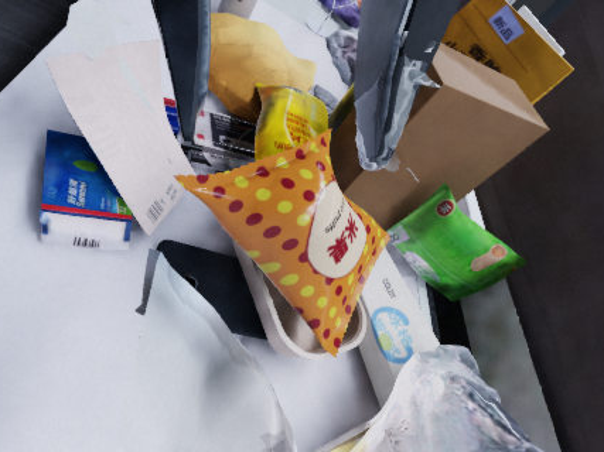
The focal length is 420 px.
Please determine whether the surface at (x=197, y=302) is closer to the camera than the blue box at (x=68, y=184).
yes
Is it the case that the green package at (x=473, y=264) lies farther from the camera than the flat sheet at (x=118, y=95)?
yes
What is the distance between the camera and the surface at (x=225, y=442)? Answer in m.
That's 0.087 m.
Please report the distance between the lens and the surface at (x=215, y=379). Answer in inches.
The surface at (x=215, y=379) sits about 3.7 in away.
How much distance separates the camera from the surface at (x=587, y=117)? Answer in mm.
631 mm or so.
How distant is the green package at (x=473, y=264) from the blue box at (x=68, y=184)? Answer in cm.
About 47.7 cm apart.
